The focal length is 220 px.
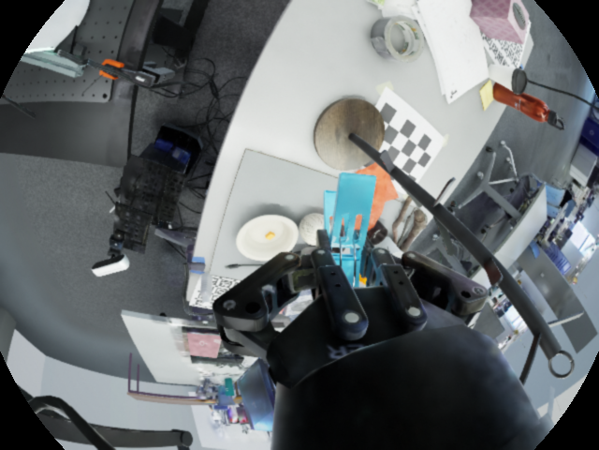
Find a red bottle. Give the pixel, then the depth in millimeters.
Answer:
(499,90), 404 millimeters

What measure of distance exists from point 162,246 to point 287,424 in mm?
1710

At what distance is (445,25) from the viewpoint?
0.292m

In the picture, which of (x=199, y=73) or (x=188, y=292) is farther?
(x=199, y=73)

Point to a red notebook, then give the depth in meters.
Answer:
(204,341), 0.864 meters

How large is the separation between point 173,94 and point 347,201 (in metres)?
1.062

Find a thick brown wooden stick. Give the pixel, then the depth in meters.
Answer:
(421,225), 0.678 meters

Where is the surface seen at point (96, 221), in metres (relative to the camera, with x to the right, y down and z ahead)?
(-1.425, -0.023, 1.118)

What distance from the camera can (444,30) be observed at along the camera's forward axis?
30.2 cm

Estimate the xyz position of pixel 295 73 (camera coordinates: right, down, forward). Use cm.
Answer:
(-0.8, -28.0, 34.9)

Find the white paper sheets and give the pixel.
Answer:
(445,37)

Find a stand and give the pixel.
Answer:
(347,148)

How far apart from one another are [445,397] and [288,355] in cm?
5.1

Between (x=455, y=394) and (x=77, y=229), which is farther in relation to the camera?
(x=77, y=229)

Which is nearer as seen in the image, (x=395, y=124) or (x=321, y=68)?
(x=321, y=68)

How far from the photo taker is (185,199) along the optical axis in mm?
1246

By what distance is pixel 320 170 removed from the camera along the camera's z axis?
50.5cm

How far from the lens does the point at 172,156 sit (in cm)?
88.2

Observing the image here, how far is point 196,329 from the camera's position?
0.813m

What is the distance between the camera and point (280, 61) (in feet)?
1.075

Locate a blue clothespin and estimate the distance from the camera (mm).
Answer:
[339,202], 128 mm

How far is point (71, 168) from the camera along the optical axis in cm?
83.3

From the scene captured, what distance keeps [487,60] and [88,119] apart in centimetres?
97.8
